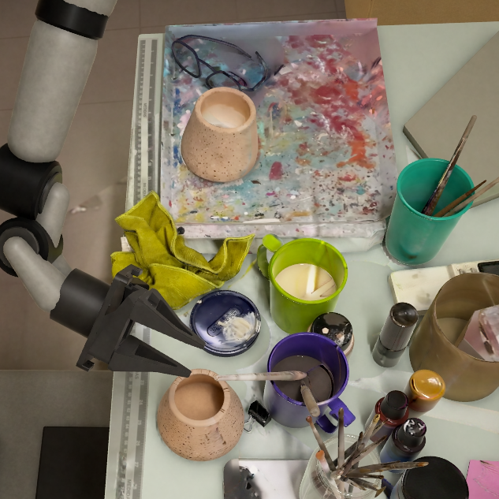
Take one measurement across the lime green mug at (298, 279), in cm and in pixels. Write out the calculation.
Physical size ≈ 9.0 cm
Edges: (270, 287), (347, 266)
Size in the image = √((347 - 270)² + (287 - 266)²) = 80 px
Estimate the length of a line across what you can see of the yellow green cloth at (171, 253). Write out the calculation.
Physical size ≈ 15.6 cm
Edges: (123, 233), (230, 278)
Size in the image = √((230 - 123)² + (278 - 233)²) = 116 px
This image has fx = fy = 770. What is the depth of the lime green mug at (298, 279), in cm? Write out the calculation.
Distance = focal length · physical size / size in the image = 770 · 9.0 / 80 = 86.6 cm
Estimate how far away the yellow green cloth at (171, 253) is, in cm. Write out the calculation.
Distance = focal length · physical size / size in the image = 770 · 15.6 / 116 = 103.6 cm
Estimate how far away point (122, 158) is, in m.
2.120
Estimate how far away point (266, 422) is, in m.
0.883
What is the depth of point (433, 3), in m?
1.917
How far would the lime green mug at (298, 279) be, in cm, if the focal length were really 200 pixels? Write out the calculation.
Distance = focal length · physical size / size in the image = 200 · 9.0 / 80 = 22.5 cm
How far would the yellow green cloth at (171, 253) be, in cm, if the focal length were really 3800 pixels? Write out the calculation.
Distance = focal length · physical size / size in the image = 3800 · 15.6 / 116 = 511.0 cm
